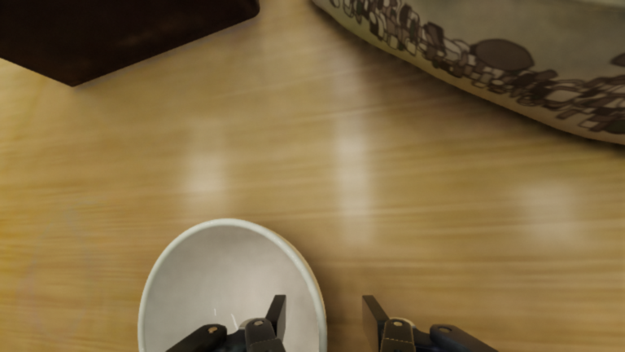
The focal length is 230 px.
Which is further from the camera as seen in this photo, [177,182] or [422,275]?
[177,182]

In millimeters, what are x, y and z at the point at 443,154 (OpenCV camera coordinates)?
(104, -17, 182)

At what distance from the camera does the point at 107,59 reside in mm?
269

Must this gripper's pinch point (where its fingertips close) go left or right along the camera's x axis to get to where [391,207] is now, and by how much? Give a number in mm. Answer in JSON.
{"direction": "right", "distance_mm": 56}

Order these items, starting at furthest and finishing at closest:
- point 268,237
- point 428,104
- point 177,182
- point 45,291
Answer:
1. point 45,291
2. point 177,182
3. point 428,104
4. point 268,237

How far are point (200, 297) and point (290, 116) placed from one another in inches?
6.89

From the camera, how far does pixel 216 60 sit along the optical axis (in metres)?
0.25

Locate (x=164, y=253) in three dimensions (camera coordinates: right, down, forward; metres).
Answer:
(-0.100, 0.052, 0.157)

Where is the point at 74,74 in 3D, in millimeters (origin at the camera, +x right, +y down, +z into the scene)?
(-291, -124, 282)

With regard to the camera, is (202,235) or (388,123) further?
(388,123)

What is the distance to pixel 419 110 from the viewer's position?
19.1 centimetres

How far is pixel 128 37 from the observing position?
0.804 ft

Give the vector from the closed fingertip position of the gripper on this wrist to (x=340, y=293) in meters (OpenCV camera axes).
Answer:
(0.015, 0.006, 0.034)

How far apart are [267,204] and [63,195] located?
0.27 meters

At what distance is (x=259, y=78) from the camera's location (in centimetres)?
23.4

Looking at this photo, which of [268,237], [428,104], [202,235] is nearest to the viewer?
[268,237]

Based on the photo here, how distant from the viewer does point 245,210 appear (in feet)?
0.71

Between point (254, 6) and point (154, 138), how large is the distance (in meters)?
0.18

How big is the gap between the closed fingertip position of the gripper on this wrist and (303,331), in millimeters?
39

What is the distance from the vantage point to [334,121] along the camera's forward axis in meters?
0.21

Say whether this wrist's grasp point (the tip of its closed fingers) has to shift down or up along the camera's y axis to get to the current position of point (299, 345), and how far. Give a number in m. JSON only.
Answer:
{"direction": "down", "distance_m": 0.036}

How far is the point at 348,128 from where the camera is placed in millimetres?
204

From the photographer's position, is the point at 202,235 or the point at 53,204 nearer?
the point at 202,235

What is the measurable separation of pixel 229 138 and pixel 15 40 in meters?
0.23

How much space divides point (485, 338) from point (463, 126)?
0.15 metres

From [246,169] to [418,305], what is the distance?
0.597 ft

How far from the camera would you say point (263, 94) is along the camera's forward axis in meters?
0.23
